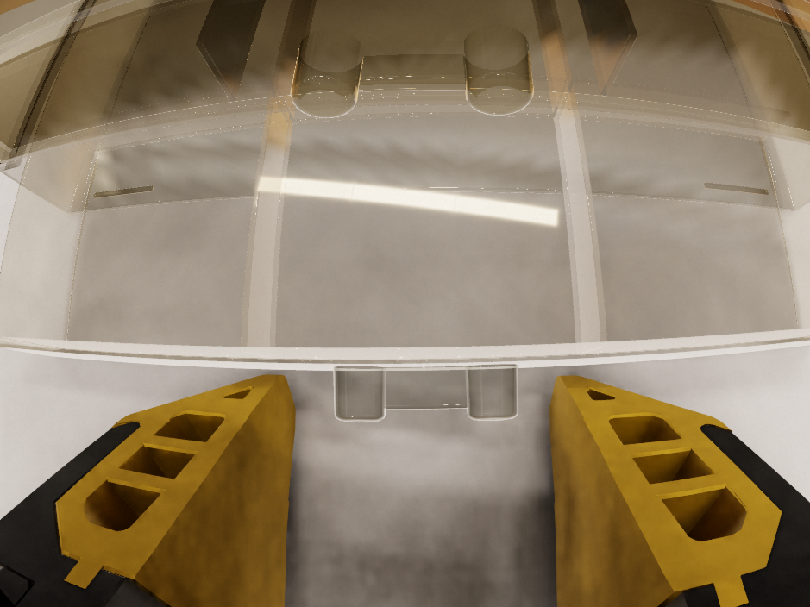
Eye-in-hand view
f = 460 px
nearest fingertip candidate the point at [549, 378] vs the point at [647, 369]	point at [549, 378]
